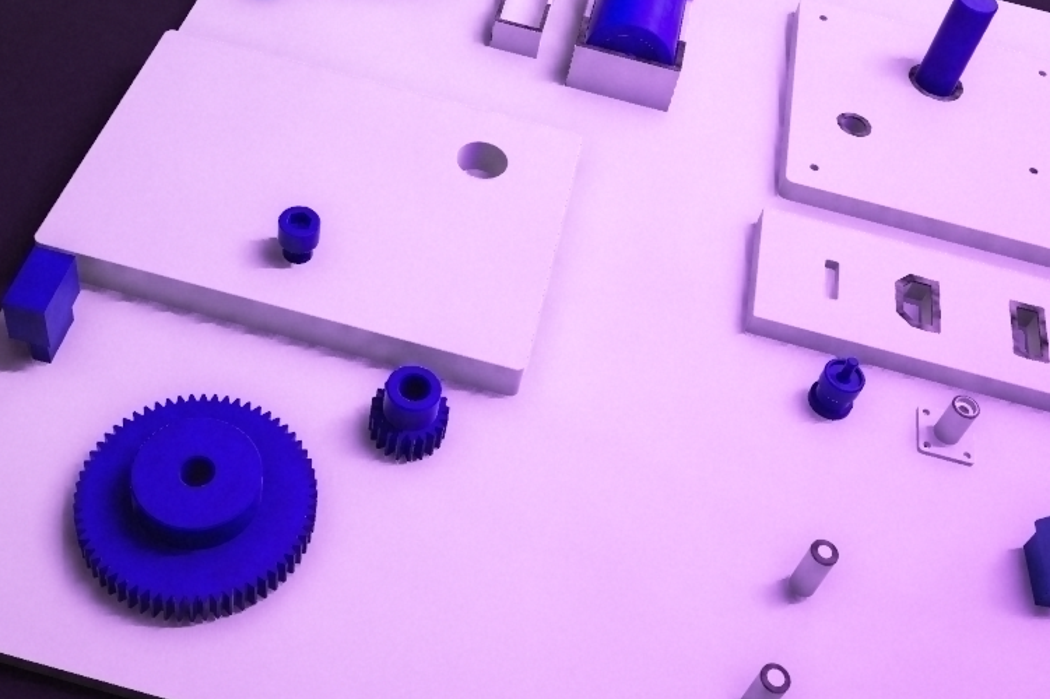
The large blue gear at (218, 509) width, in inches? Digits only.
2.4
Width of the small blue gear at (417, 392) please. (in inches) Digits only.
0.9
